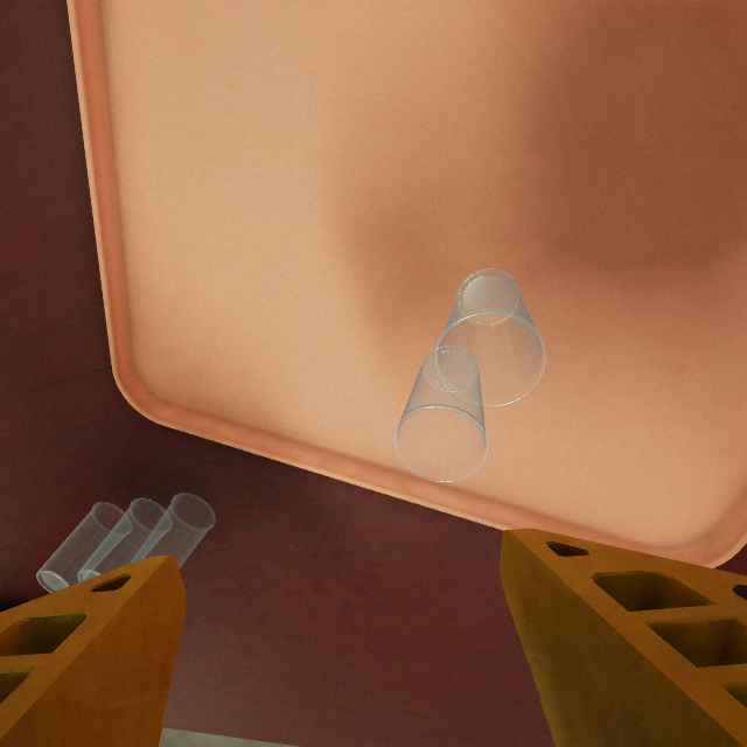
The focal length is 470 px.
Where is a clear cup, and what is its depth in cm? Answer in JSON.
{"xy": [474, 351], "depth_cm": 17.1}
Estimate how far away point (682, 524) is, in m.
0.208
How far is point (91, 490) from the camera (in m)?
0.321
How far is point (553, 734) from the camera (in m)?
0.078
